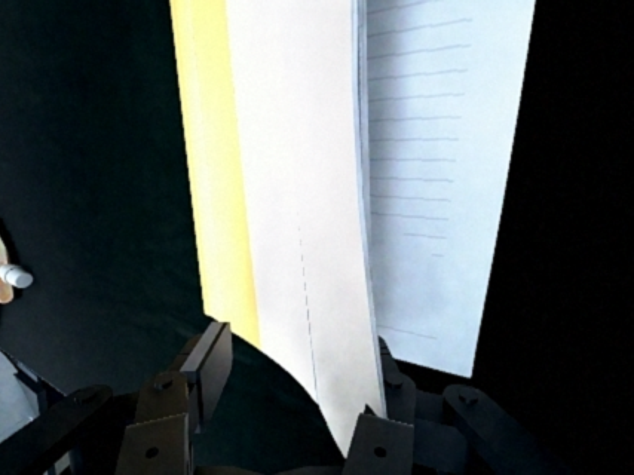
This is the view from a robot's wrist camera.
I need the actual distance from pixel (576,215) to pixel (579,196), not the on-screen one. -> 0.3 inches
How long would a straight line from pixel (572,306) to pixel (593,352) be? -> 0.8 inches
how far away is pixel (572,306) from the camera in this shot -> 5.1 inches
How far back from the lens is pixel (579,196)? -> 4.7 inches
